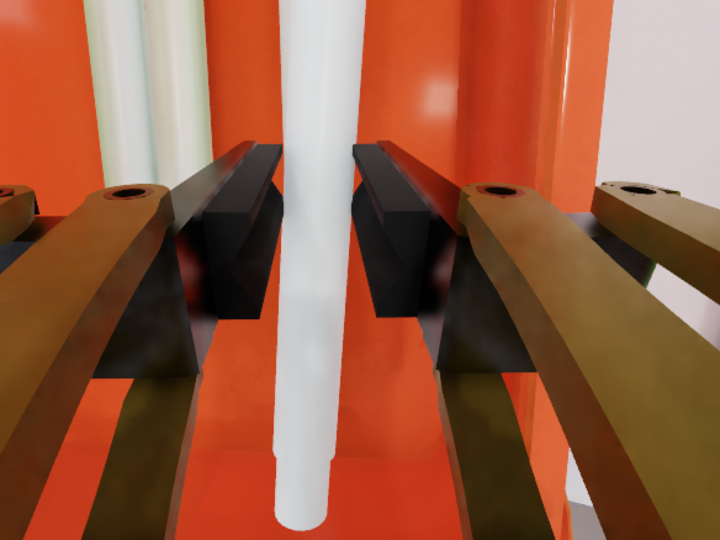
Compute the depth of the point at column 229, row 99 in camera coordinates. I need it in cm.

18.9 cm

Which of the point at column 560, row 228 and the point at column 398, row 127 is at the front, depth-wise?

the point at column 560, row 228

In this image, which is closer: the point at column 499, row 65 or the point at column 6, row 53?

the point at column 499, row 65

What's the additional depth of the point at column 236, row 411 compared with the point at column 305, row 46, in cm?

9.8 cm

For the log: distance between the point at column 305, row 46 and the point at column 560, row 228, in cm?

9.9 cm

